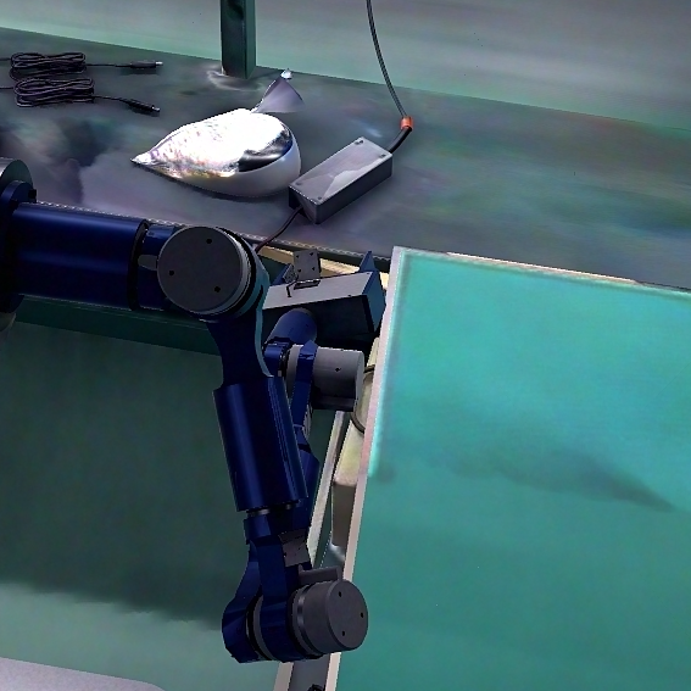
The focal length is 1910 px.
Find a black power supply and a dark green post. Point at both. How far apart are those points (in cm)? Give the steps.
Black power supply: pixel (377, 162), depth ≈ 261.9 cm
Dark green post: pixel (234, 28), depth ≈ 275.5 cm
Difference across the image ≈ 28.7 cm
Depth difference = 275.5 - 261.9 = 13.6 cm
Straight-line distance = sqrt(difference across the image^2 + depth difference^2) = sqrt(28.7^2 + 13.6^2) = 31.8 cm
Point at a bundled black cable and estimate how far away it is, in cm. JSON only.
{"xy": [70, 65], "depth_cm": 281.4}
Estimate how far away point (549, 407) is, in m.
2.281
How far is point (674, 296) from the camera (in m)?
2.417
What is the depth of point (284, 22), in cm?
294.1
